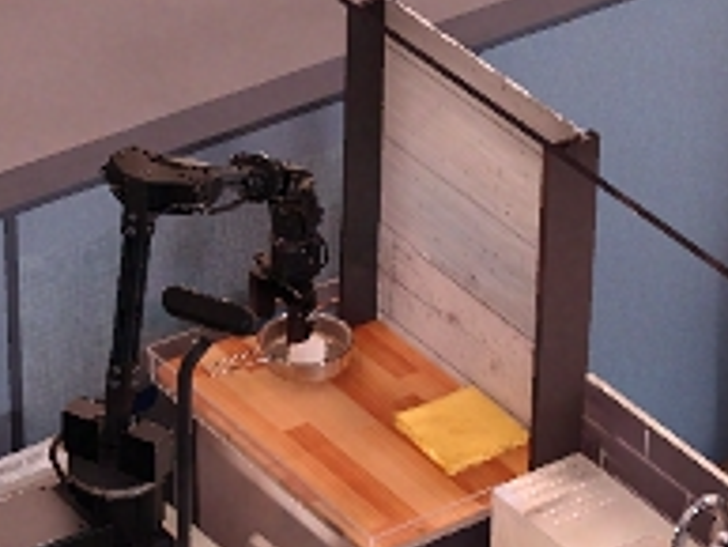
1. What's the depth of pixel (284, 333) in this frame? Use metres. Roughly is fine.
4.5 metres
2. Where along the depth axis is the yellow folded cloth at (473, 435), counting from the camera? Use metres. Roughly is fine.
4.4 metres
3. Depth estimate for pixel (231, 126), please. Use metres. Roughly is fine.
4.5 metres
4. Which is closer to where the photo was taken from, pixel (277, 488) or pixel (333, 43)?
Pixel (277, 488)
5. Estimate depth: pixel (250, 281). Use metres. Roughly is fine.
4.4 metres
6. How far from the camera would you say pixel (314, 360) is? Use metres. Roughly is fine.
4.5 metres
